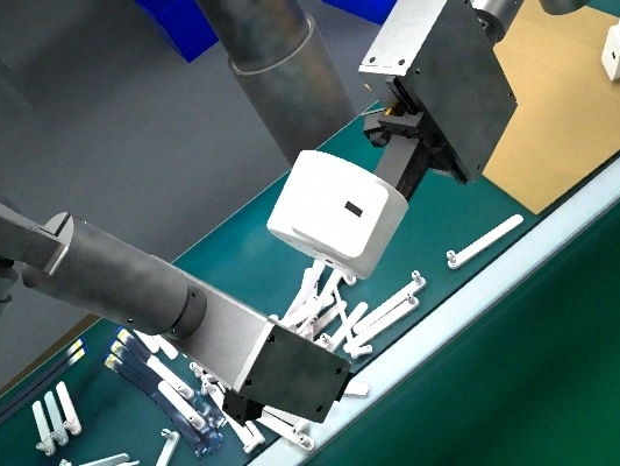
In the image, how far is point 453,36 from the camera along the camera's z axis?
1.346ft

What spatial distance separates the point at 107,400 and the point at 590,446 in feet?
1.953

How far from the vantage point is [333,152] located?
0.899m

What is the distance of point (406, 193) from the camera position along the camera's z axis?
1.444ft

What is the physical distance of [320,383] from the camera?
0.352m

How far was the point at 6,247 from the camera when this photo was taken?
255 mm

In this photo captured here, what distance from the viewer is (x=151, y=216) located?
2.235 metres

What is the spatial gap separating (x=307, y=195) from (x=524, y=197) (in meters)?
0.430

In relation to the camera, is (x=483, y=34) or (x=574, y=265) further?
(x=574, y=265)

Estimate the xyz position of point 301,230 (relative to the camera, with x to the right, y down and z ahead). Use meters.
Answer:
(-0.005, -0.002, 0.346)

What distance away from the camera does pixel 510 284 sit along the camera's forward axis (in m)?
0.639

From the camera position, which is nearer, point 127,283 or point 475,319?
point 127,283

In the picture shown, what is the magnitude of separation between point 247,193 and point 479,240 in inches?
57.72

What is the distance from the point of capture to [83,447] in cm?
74.3

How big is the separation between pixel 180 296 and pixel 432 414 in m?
0.366

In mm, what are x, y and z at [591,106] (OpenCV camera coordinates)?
(362, -163, 738)
